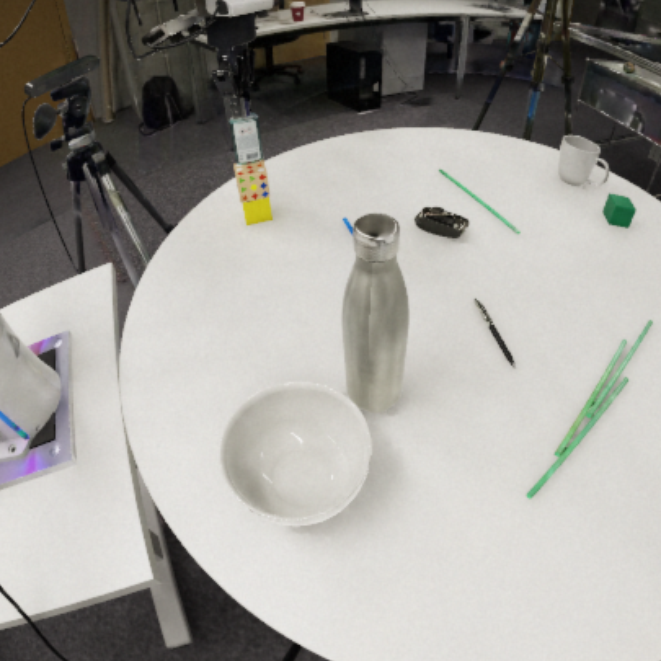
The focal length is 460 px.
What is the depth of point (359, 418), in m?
0.464
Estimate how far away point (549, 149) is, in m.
1.028
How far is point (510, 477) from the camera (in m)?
0.509
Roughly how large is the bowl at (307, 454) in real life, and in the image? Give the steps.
True size ~ 15.2 cm
Edge pixels: (219, 453), (372, 453)
Apparent size = 372 - 219 = 153 px
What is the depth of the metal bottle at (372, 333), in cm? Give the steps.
True size ~ 6.4 cm
Edge pixels: (343, 333), (408, 333)
Apparent size = 408 - 343 = 65 px
Depth = focal length * true size / apparent size = 460 * 6.4 / 65 = 45.3 cm
